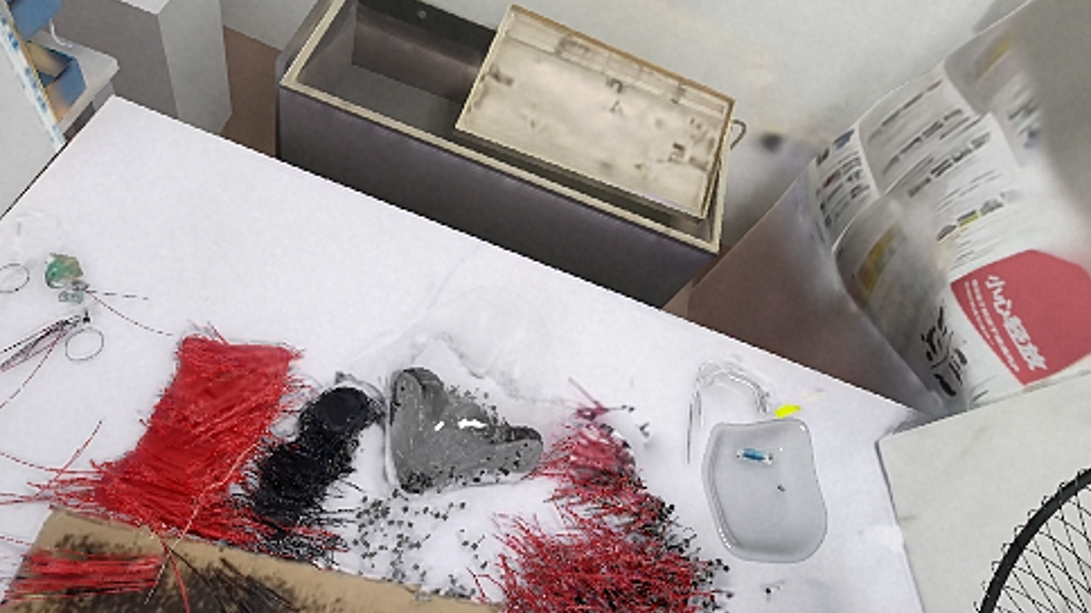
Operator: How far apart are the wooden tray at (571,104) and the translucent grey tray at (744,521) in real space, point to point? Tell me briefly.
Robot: Looks like 687 mm.
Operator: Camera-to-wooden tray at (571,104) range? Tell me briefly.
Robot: Approximately 1215 mm.
